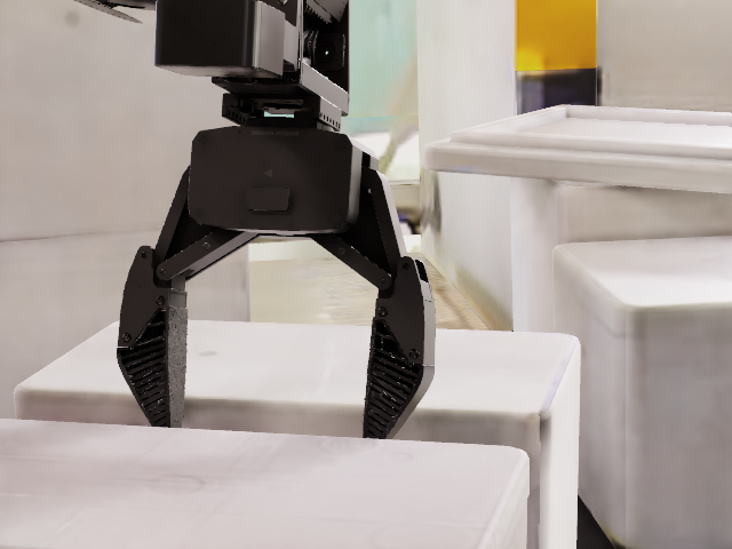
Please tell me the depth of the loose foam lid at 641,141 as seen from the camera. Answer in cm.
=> 128.8 cm
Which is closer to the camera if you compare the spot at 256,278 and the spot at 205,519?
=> The spot at 205,519
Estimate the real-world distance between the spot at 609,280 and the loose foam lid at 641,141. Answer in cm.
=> 18.5 cm
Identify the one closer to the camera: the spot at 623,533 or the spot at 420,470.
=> The spot at 420,470
